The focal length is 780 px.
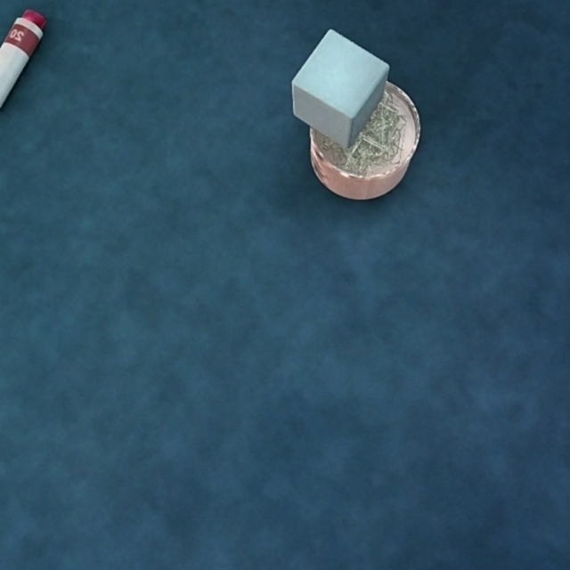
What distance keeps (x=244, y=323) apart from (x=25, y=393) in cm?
12.7

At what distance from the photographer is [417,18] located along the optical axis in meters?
0.483

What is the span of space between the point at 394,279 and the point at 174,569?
0.650 ft

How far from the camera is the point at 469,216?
45.3 cm

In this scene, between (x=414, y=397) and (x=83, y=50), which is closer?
(x=414, y=397)

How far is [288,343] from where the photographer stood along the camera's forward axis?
0.437 meters

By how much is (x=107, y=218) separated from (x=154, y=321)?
6.8 centimetres

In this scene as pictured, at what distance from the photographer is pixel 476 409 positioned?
1.401 ft

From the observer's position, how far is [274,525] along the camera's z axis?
414 mm

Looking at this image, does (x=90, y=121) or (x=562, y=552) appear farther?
(x=90, y=121)

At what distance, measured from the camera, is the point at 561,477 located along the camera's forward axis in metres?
0.418

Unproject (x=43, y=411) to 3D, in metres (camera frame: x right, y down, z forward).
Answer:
(-0.134, 0.070, 0.430)

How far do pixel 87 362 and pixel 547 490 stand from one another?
0.260 m

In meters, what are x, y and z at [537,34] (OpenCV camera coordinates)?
(0.155, -0.154, 0.479)

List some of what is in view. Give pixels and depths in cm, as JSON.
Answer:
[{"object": "round pale pink tin", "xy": [388, 149], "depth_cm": 42.3}, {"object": "pale cube", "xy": [339, 65], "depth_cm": 39.6}]

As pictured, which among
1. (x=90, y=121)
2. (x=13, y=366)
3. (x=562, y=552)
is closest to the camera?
(x=562, y=552)

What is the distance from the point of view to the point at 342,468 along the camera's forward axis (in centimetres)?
42.1

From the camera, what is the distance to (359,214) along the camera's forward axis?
17.87 inches
